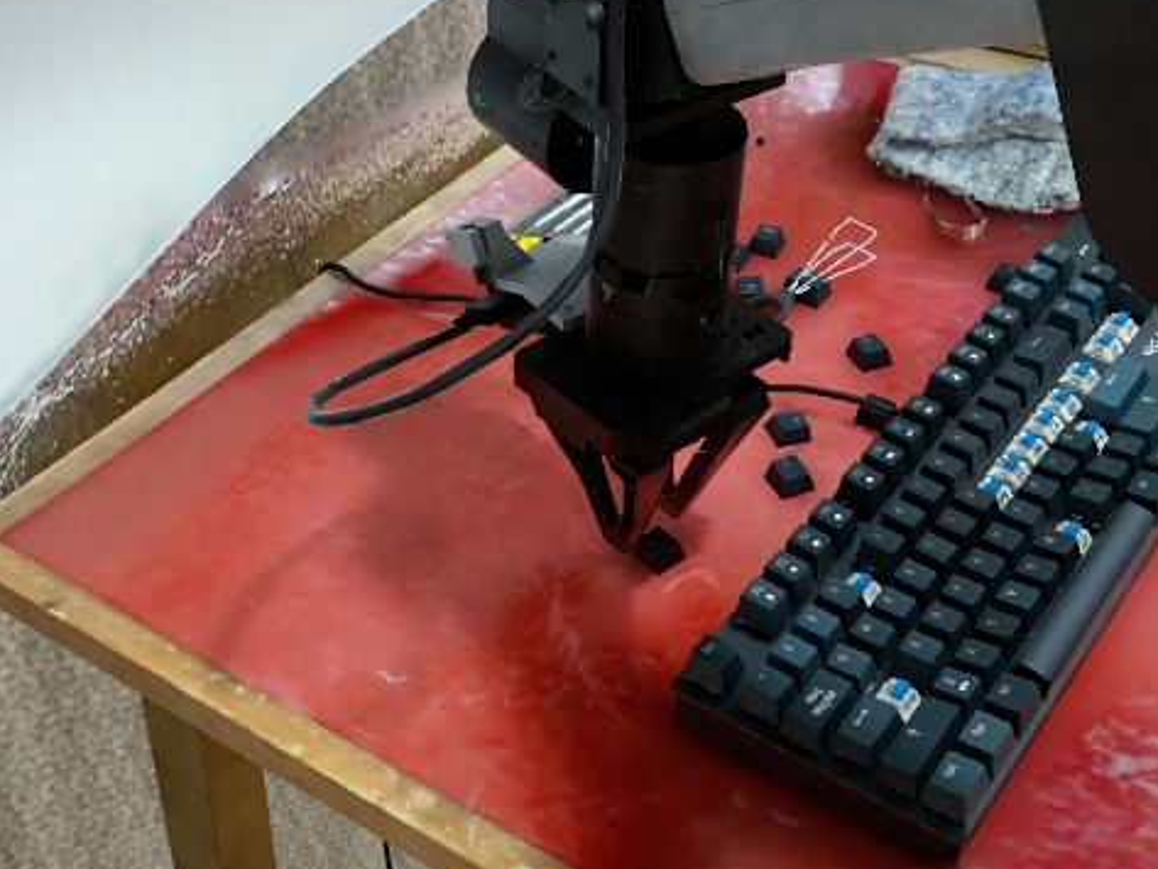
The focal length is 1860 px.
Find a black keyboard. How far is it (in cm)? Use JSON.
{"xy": [995, 446], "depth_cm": 83.9}
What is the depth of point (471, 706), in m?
0.761
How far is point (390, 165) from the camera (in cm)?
107.2
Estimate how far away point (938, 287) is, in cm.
99.0
